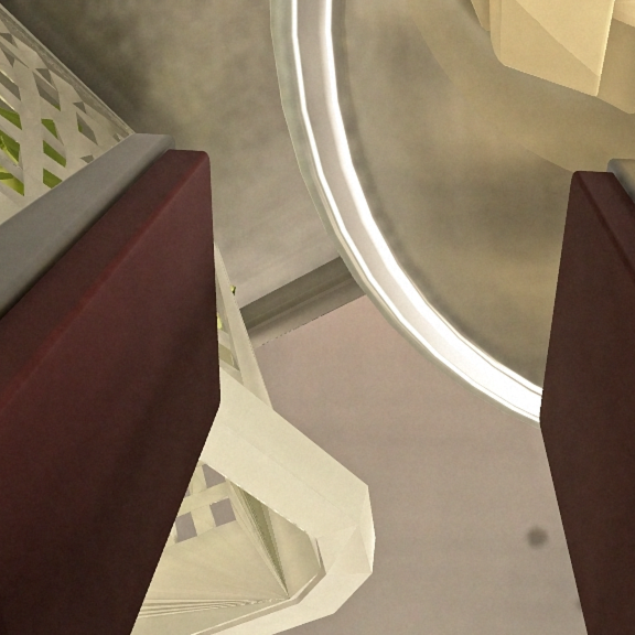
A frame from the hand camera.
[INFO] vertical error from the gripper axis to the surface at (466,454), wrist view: Down: 0.244 meters
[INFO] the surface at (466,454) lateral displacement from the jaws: Right: 0.031 meters
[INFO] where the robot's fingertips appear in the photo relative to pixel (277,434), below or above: Above
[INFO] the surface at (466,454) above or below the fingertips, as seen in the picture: Below
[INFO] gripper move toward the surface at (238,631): Left: 0.038 meters; down: 0.126 meters; forward: 0.087 meters
